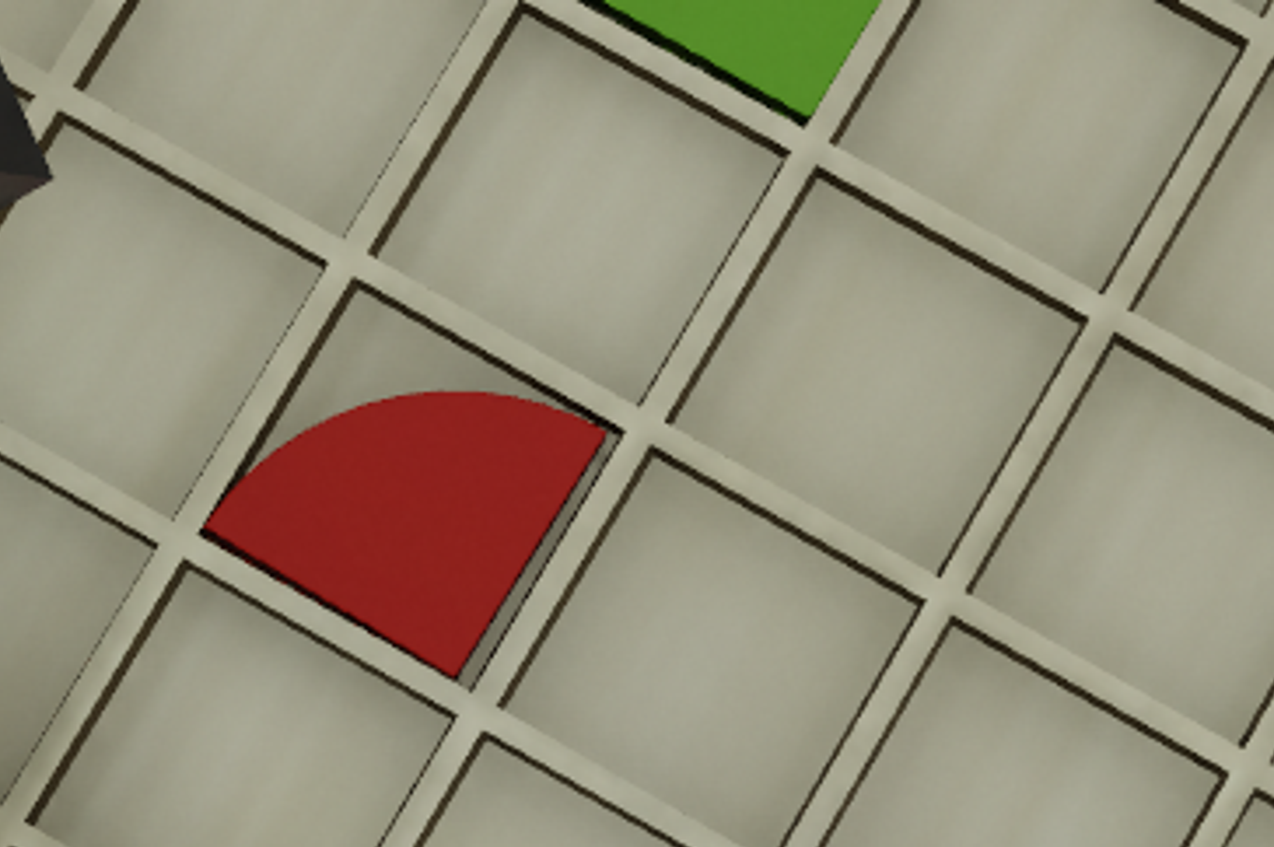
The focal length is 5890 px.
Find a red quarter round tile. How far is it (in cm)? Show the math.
Position in the image: (348, 491)
Edges: (313, 427), (531, 558)
Apparent size = sqrt((531 - 313)**2 + (558 - 427)**2) = 254 px
True size ~ 2.1 cm
Distance = focal length * true size / apparent size = 5890 * 2.1 / 254 = 48.7 cm
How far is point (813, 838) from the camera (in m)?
0.488
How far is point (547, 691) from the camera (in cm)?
49.3
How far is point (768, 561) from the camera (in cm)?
49.5
